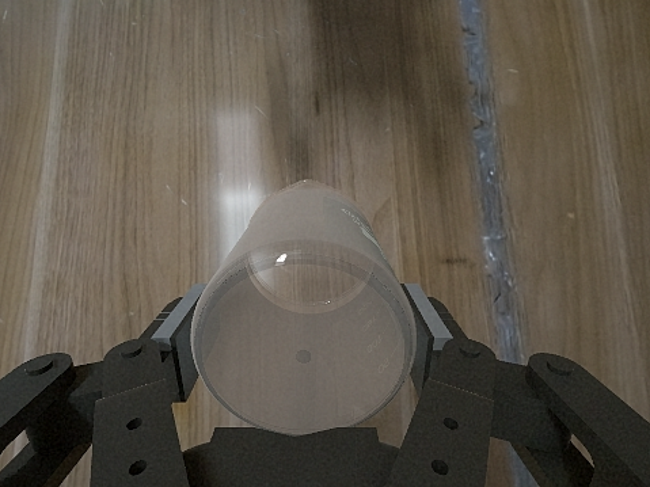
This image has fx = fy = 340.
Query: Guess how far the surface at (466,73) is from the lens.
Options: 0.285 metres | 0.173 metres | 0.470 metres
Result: 0.285 metres
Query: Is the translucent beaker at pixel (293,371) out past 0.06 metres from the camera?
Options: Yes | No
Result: Yes
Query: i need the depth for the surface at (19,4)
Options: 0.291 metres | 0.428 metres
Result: 0.291 metres
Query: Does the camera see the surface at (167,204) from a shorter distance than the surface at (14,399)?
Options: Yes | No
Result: No
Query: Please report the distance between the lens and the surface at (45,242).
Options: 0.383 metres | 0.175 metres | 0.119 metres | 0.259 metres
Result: 0.259 metres
